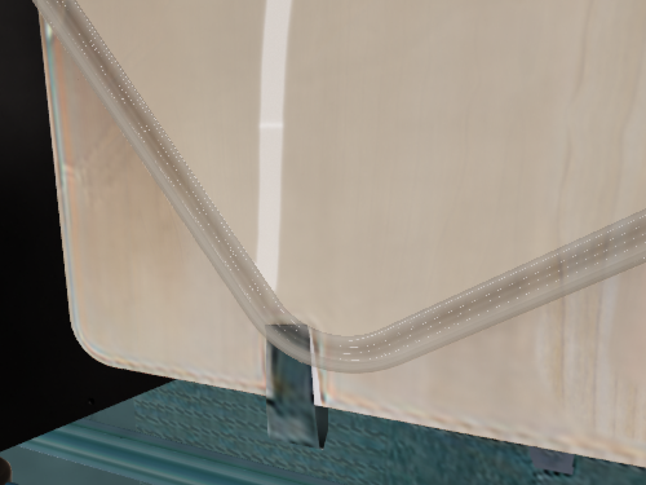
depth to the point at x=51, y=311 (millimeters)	638
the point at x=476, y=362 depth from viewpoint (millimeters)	263
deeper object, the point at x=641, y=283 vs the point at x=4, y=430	point at x=4, y=430
